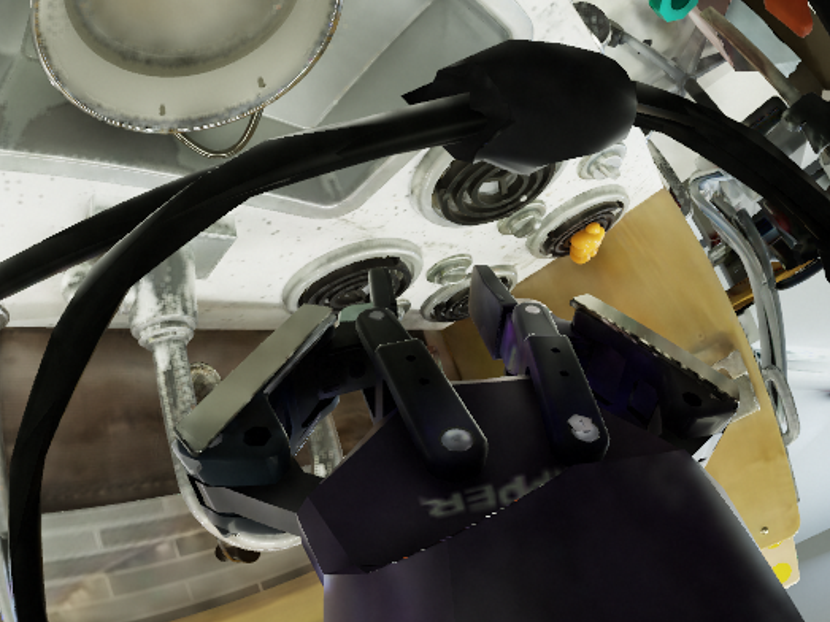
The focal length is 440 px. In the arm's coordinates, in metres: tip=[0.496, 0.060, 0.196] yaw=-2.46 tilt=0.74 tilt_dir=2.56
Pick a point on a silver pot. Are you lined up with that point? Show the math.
Silver pot: at (164, 21)
Where the gripper would land if lowered vertically: (316, 45)
Error right in the picture ≈ -0.082 m
Error up in the picture ≈ 0.047 m
Picture right, in the arm's axes = (cos(yaw), sin(yaw)) = (cos(-2.46), sin(-2.46)) = (-0.777, -0.630)
Picture up, in the arm's axes = (-sin(yaw), cos(yaw)) = (0.630, -0.777)
Move = error right · picture right + error up · picture up = -0.082 · (-0.777, -0.630) + 0.047 · (0.630, -0.777) = (0.093, 0.015) m
Goal = tip + move = (0.496, 0.060) + (0.093, 0.015) = (0.589, 0.075) m
Distance to move = √(0.093² + 0.015²) = 0.094 m
Lined up (within 0.02 m)? 0.094 ≥ 0.02, so no
